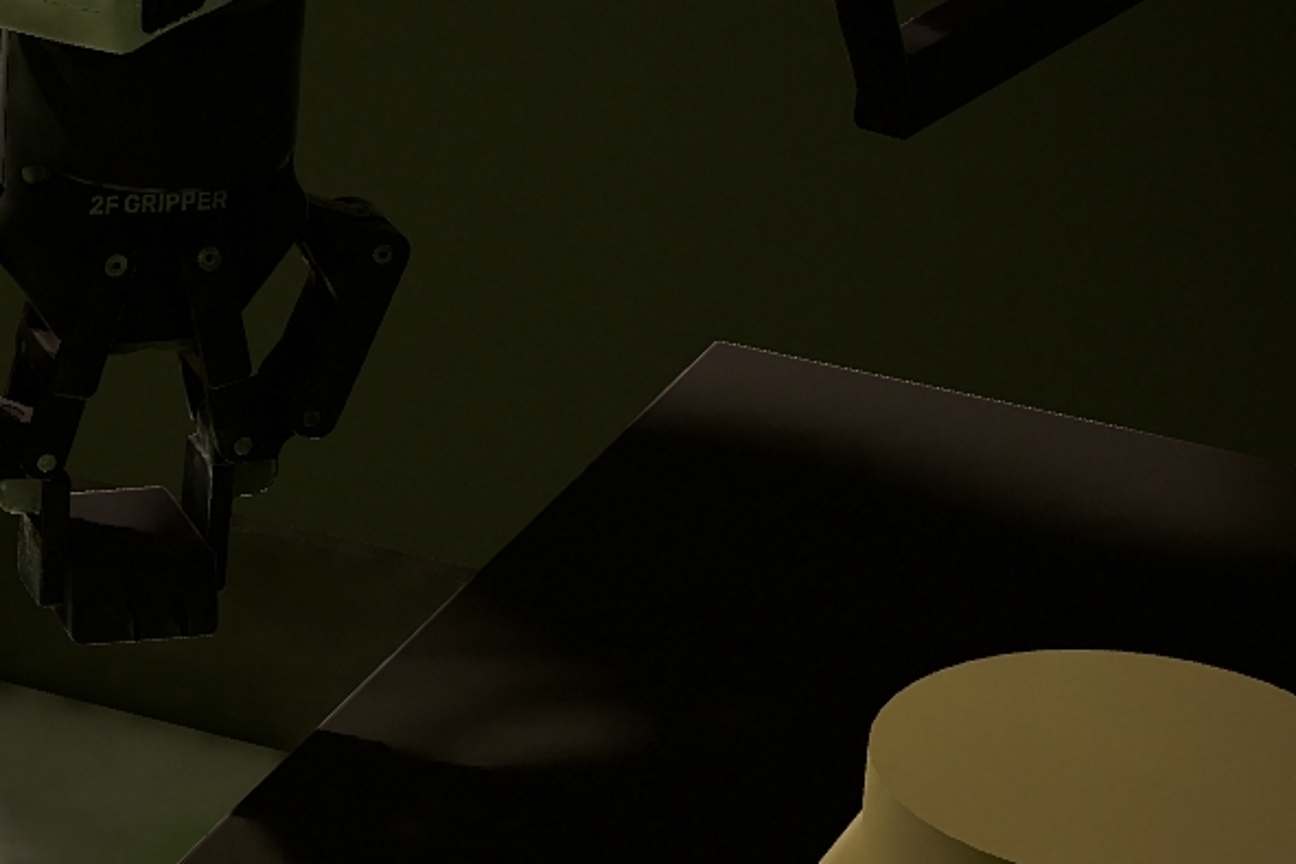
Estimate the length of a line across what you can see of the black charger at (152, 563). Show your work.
Real span: about 3.9 cm
Endpoints: (63, 570), (216, 559)
Span in the image = sqrt((216 - 63)^2 + (570 - 559)^2) = 153 px
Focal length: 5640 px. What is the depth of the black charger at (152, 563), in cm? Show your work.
Distance = focal length * real span / span in the image = 5640 * 3.9 / 153 = 143.8 cm
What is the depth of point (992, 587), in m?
1.596
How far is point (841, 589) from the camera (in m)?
1.590
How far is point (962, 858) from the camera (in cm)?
107.0
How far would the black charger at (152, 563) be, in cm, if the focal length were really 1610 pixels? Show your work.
Distance = focal length * real span / span in the image = 1610 * 3.9 / 153 = 41.0 cm
